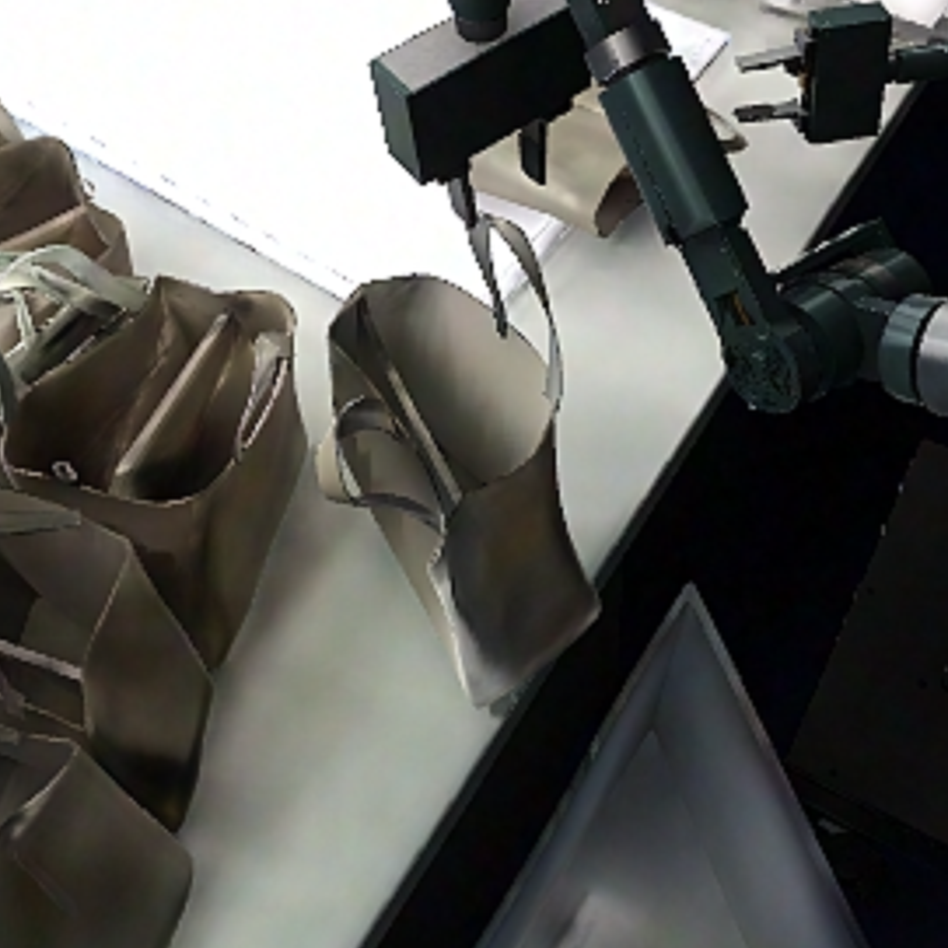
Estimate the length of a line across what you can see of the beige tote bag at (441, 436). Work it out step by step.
Real span: about 39.5 cm
Edge pixels: (416, 273), (485, 706)
Span in the image = sqrt((485 - 416)^2 + (706 - 273)^2) = 438 px
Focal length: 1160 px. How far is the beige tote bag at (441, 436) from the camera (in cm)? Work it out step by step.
Depth = focal length * real span / span in the image = 1160 * 39.5 / 438 = 104.6 cm
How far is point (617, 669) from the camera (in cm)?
181.3
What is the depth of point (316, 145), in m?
1.462
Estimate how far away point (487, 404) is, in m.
1.082
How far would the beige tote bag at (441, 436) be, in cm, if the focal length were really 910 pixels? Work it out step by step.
Depth = focal length * real span / span in the image = 910 * 39.5 / 438 = 82.1 cm
